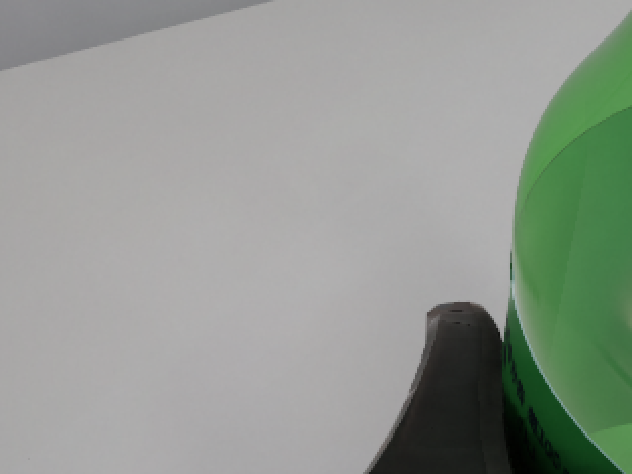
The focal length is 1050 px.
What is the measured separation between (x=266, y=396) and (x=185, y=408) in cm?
2.3

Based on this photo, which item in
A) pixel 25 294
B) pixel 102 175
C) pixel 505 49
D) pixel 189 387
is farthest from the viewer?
pixel 505 49

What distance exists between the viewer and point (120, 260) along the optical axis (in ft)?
1.085

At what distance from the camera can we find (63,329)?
0.314 m

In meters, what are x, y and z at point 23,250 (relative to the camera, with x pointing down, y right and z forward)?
(0.004, -0.093, 0.337)

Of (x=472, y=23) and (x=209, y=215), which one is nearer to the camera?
(x=209, y=215)

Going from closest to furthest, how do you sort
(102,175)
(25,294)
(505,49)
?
(25,294)
(102,175)
(505,49)

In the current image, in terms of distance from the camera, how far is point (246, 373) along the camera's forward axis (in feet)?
0.973

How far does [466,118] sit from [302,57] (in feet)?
0.227

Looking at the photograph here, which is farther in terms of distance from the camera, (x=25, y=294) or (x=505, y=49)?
(x=505, y=49)

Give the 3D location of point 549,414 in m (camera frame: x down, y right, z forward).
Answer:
(0.014, 0.019, 0.084)

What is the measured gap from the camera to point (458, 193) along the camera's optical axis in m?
0.338

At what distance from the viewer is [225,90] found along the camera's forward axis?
38.3 cm

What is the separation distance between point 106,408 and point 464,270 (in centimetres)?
11.2

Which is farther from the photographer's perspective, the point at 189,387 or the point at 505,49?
the point at 505,49

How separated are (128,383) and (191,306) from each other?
0.102 ft

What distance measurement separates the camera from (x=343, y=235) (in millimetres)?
329

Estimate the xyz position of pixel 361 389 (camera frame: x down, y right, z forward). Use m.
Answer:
(0.043, 0.013, 0.289)

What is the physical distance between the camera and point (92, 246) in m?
0.336

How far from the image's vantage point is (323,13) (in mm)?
410

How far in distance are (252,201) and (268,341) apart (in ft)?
0.190

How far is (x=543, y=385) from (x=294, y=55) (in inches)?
12.64

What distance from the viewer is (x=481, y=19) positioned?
399 mm
